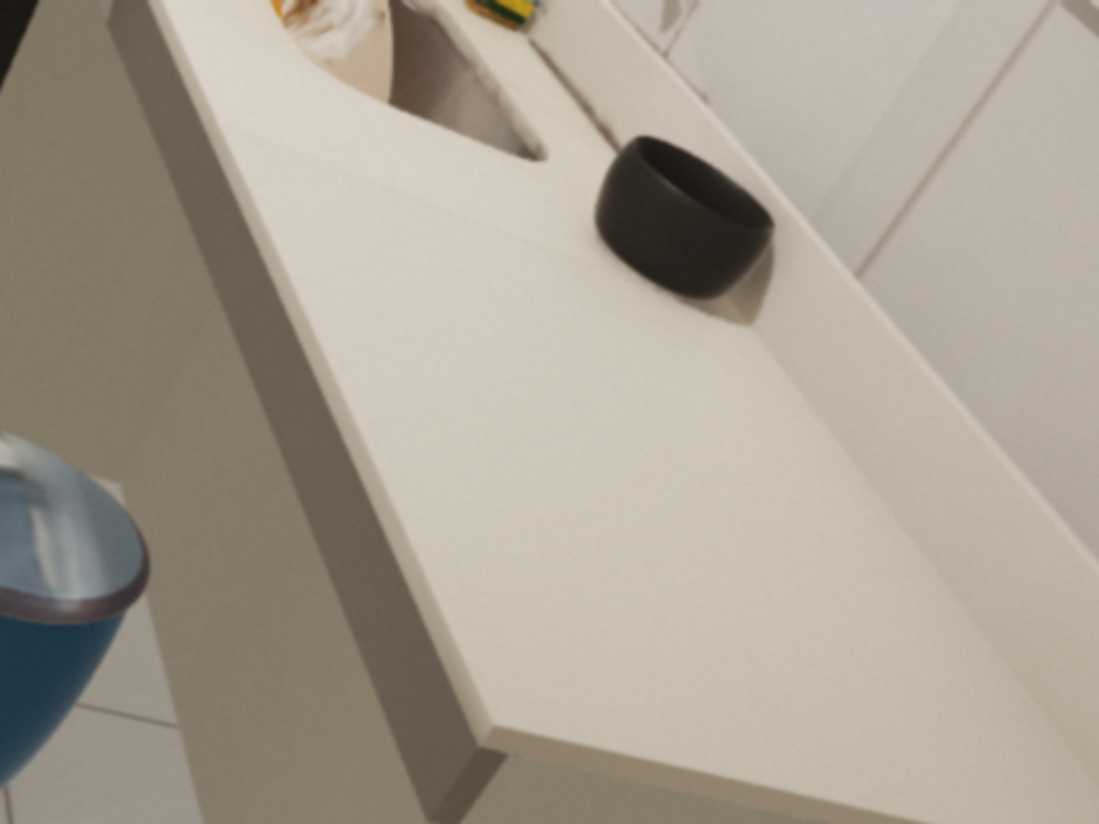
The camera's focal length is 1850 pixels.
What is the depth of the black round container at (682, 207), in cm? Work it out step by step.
Real size ≈ 16.3 cm
Edges: (606, 173), (751, 270)
Size in pixels = √((751 - 606)² + (270 - 173)²) = 174 px
Distance = focal length · real size / size in pixels = 1850 · 16.3 / 174 = 173.3 cm
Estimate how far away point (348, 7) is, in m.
2.02
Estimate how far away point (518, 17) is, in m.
2.24
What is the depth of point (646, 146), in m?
1.77
